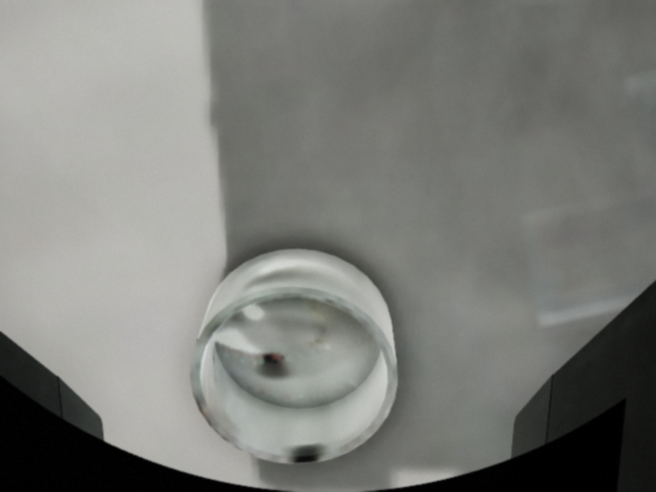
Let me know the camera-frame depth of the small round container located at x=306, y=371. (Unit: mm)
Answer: Its depth is about 130 mm.
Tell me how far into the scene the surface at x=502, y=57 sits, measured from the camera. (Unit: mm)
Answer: Around 112 mm.
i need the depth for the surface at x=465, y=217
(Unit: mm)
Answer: I'd say 122 mm.
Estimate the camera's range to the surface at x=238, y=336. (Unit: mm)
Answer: It's 128 mm away.
